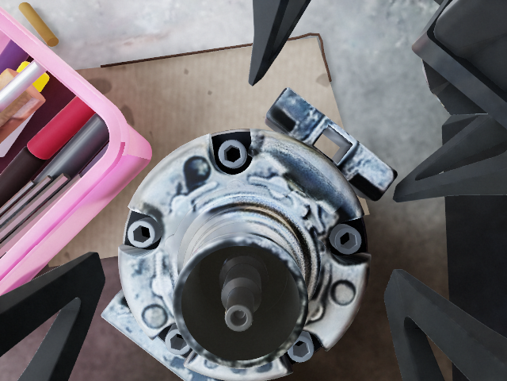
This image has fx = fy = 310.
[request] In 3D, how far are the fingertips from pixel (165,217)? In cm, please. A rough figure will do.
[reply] 5cm
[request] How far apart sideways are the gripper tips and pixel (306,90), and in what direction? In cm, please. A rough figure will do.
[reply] 5cm right
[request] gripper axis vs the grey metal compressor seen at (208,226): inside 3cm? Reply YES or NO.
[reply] YES
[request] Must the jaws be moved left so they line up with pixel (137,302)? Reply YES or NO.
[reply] YES
